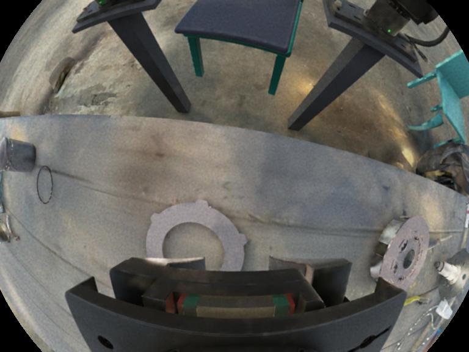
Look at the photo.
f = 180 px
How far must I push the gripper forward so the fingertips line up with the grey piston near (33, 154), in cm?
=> 3.1 cm in the pointing direction.
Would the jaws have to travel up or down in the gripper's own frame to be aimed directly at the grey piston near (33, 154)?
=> Move the gripper up.
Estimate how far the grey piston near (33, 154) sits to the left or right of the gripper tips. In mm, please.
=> Just about 340 mm left.
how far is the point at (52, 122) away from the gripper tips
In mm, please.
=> About 335 mm from the point at (52, 122).
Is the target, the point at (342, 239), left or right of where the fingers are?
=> right
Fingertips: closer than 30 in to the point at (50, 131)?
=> Yes.
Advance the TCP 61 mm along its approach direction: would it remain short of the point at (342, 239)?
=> No.
